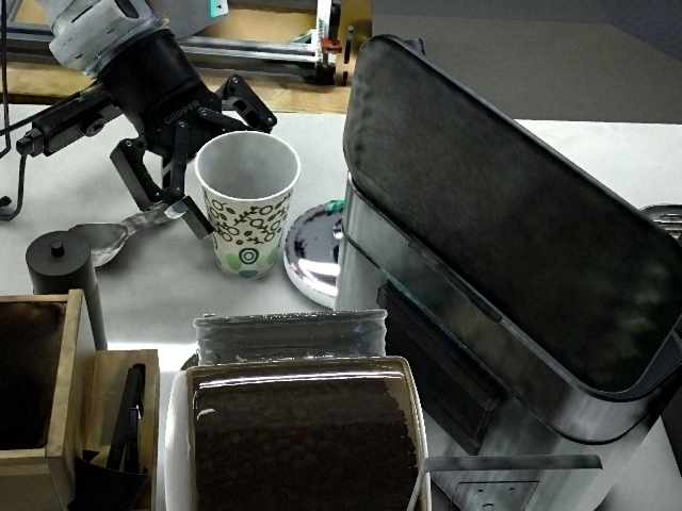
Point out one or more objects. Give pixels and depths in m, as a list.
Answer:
- patterned cup [238, 196]: 0.790 m

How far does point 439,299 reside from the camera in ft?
1.786

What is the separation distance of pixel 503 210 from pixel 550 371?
0.316ft

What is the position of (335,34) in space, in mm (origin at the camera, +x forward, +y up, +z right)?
(1180, 302, -8)

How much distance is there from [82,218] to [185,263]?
11.4 cm

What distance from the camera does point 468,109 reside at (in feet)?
1.514

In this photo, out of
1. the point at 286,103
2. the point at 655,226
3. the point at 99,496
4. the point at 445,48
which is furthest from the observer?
the point at 445,48

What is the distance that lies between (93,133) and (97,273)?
130 millimetres

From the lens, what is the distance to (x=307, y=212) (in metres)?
0.827

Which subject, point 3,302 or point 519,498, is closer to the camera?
point 3,302

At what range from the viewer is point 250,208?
27.61 inches

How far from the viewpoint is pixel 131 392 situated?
0.525 m

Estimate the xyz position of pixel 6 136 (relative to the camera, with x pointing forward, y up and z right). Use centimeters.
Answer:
(83.4, 11.5, -32.3)

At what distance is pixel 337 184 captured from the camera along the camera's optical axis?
0.882 metres

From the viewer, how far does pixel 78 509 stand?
0.465 metres

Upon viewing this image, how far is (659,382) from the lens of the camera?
483 mm

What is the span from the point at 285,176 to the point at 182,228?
12.7 centimetres

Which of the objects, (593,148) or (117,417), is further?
(593,148)
